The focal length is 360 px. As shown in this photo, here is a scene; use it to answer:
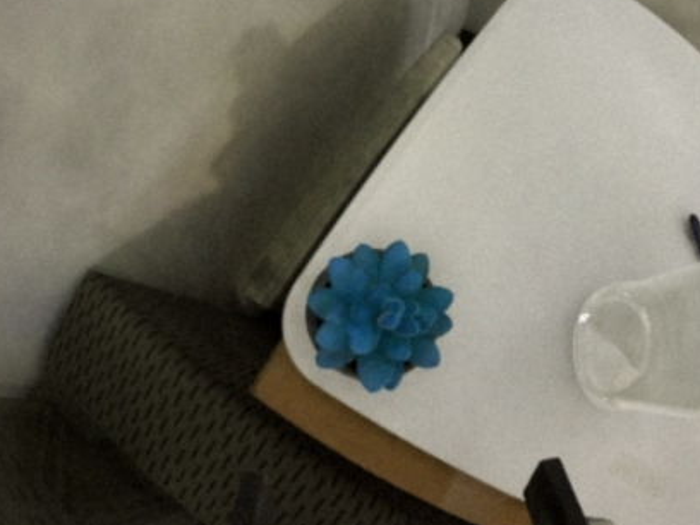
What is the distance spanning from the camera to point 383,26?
1.747ft

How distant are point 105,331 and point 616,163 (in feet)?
1.52

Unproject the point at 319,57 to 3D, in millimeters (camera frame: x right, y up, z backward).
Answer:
(-44, 285, -444)

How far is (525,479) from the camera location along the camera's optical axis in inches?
7.18

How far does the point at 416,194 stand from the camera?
0.23 meters

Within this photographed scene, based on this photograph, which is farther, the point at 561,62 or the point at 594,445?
the point at 561,62

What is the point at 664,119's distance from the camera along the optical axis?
0.788 feet

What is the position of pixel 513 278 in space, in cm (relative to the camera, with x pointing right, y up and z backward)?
(10.4, -1.0, -21.3)

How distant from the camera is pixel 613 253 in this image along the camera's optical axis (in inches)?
8.39

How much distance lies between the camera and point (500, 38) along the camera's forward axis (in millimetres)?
261

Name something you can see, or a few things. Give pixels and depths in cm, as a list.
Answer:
- blue succulent (393,325): 13.4 cm

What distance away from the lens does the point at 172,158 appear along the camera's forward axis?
32.7 cm

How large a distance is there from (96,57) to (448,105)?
0.868 feet

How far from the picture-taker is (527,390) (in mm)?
196

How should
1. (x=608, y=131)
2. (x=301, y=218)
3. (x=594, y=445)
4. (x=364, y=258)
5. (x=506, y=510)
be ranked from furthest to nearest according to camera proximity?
(x=301, y=218) → (x=608, y=131) → (x=506, y=510) → (x=594, y=445) → (x=364, y=258)

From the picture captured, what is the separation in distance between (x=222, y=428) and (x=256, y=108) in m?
0.35

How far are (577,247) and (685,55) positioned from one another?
1.271ft
